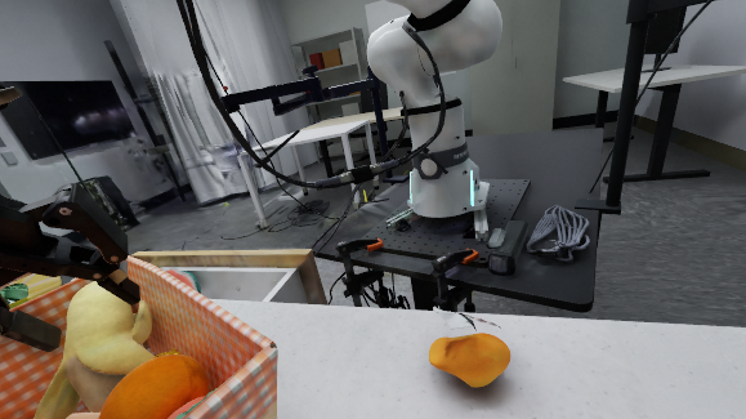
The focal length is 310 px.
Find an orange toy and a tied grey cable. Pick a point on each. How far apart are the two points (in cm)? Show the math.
Orange toy: at (473, 364), depth ~ 21.0 cm
Tied grey cable: at (545, 222), depth ~ 67.0 cm
Difference across the image ~ 32.5 cm
Depth difference = 67.0 - 21.0 = 46.0 cm
Distance = sqrt(difference across the image**2 + depth difference**2) = sqrt(32.5**2 + 46.0**2) = 56.3 cm
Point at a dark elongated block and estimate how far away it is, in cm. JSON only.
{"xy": [509, 244], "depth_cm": 57.4}
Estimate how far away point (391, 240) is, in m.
0.717
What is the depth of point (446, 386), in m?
0.236
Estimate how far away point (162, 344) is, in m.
0.299
